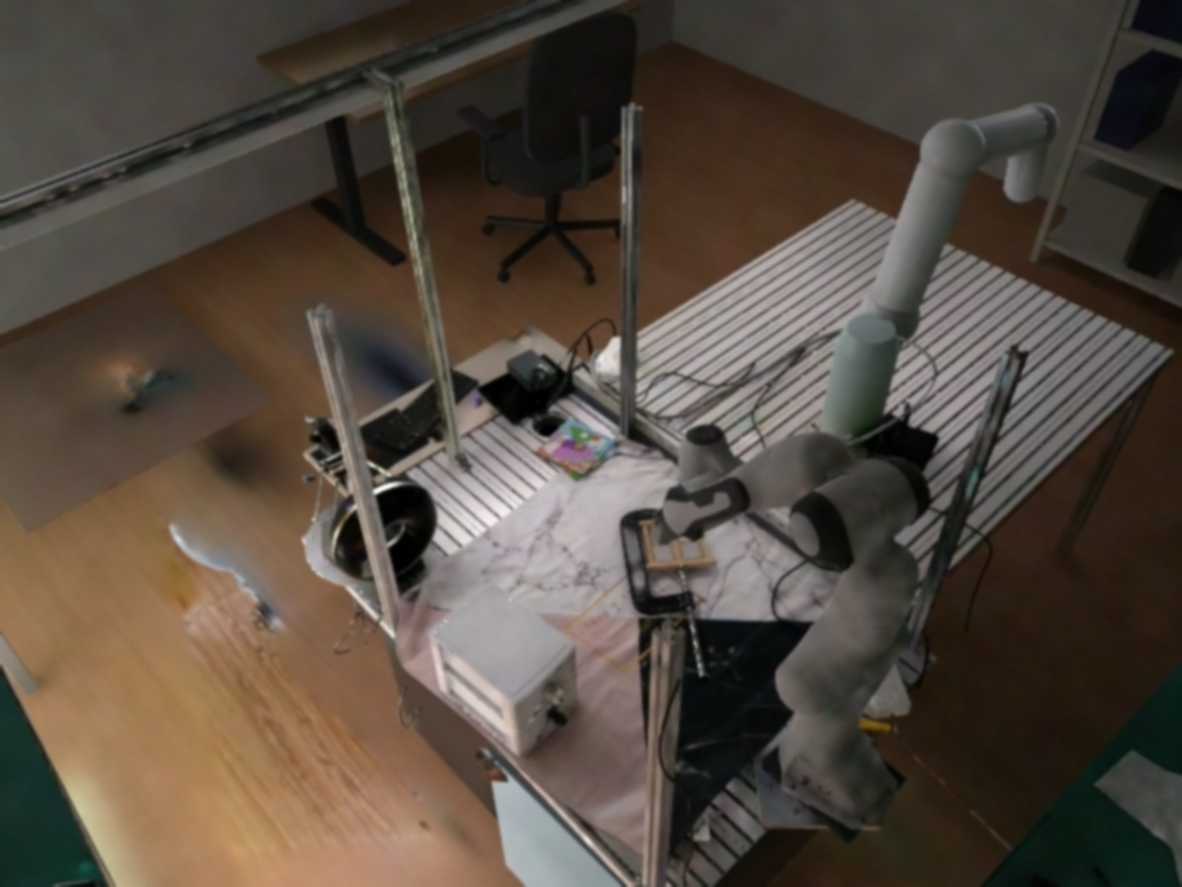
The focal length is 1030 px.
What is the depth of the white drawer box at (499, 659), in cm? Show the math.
Actual size: about 30.0 cm
Endpoints: (447, 615), (566, 717)
Size in pixels = sqrt((566 - 447)^2 + (717 - 615)^2) = 157 px
Depth = focal length * actual size / size in pixels = 1030 * 30.0 / 157 = 196.8 cm
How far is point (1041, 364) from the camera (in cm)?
271.9
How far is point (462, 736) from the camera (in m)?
2.441
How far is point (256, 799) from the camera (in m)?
2.751
